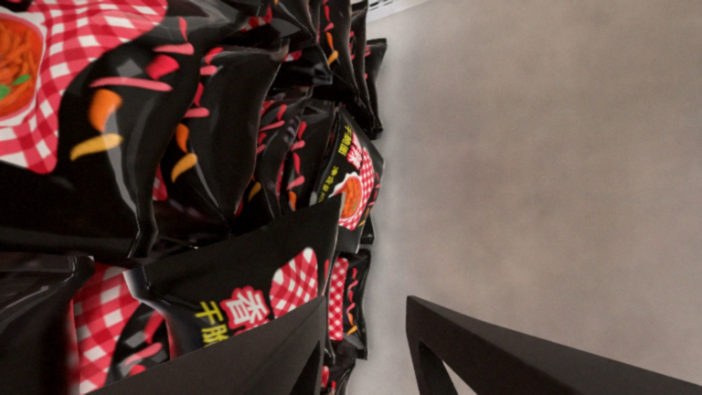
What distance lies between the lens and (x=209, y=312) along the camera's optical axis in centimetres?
9.5

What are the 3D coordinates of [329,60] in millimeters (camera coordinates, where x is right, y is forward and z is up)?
(-23, 232, 146)

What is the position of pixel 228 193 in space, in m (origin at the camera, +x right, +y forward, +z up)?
(-0.072, 0.128, 0.002)

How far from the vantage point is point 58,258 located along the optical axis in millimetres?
85

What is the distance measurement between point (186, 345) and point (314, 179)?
13.9 centimetres

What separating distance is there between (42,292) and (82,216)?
0.098 feet

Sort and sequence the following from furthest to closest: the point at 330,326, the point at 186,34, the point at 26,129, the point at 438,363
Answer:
1. the point at 330,326
2. the point at 186,34
3. the point at 26,129
4. the point at 438,363

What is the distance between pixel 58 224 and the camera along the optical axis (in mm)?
90

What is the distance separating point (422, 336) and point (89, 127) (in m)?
0.151

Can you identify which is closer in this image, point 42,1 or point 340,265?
point 42,1

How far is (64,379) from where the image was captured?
0.089 m

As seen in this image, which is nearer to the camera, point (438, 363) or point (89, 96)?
point (438, 363)

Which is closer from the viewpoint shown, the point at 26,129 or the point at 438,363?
the point at 438,363

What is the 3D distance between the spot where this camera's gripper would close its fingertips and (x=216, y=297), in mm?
70

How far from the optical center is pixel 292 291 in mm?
127

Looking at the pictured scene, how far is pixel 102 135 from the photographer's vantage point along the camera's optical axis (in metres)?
0.094

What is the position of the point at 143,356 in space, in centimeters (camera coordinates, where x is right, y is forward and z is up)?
(-10.2, 10.7, -7.8)

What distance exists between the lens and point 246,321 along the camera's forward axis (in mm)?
105

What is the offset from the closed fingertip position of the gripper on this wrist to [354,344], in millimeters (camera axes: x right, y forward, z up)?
(-1, 203, -148)

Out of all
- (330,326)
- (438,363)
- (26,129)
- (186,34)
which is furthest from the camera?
(330,326)

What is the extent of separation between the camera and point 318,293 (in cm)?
15.0

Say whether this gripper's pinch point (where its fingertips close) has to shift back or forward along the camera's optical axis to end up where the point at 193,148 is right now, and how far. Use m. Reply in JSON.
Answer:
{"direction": "forward", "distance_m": 0.040}

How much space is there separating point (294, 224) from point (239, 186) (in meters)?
0.041

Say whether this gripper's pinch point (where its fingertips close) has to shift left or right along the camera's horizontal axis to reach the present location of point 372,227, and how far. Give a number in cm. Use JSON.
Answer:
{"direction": "right", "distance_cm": 2.6}

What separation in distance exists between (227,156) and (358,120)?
0.198 m

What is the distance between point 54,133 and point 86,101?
0.057 ft

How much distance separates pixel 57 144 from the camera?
3.51 inches
